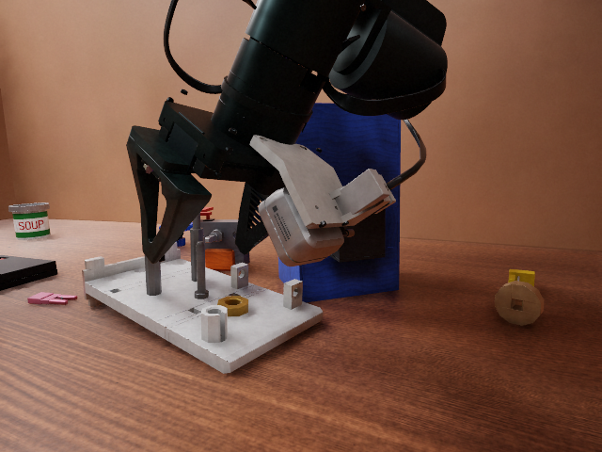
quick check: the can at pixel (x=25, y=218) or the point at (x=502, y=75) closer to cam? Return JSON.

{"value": "point at (x=502, y=75)"}

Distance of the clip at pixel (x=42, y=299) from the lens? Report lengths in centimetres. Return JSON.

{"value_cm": 42.7}

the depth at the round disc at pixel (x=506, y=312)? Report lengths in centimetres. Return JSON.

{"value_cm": 34.4}

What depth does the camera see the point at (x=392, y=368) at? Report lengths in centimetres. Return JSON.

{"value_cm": 27.6}

